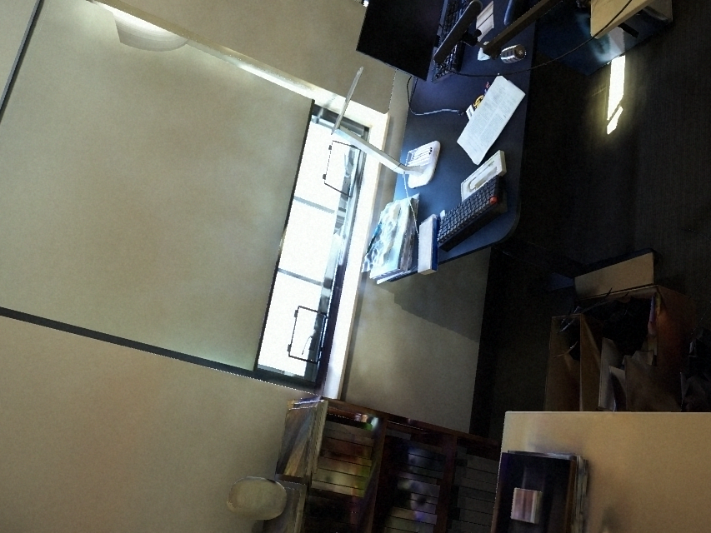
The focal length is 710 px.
What's the camera depth reading for the white desk lamp @ (424,171) (metres)? Number only.

2.77

What's the camera depth reading for the dark keyboard @ (456,228) (metres)? Number only.

2.36

What's the camera depth reading for the reading material @ (397,271) (metres)? Number only.

2.68

What's the camera depth reading for the white paper sheets @ (478,127) (metres)? Number only.

2.53

What's the camera depth reading for point (129,180) (metres)? Number only.

2.62

What's the camera depth reading for point (441,94) (metres)? Number only.

2.86

